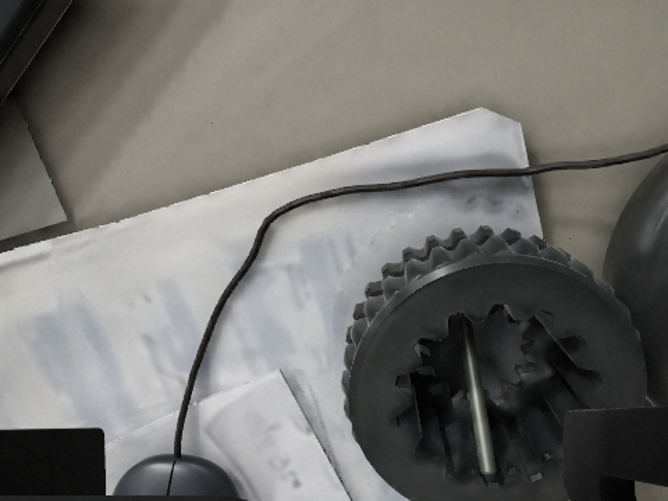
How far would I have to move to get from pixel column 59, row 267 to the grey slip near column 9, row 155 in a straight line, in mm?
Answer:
~44 mm
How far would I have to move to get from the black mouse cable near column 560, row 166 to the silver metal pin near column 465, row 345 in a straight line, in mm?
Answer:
~69 mm
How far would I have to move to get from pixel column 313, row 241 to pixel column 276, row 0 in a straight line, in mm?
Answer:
~83 mm
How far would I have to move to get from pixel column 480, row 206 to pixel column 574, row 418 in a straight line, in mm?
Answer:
~101 mm
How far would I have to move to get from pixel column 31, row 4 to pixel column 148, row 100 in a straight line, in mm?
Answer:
~42 mm
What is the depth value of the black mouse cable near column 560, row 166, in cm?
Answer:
~16.6 cm
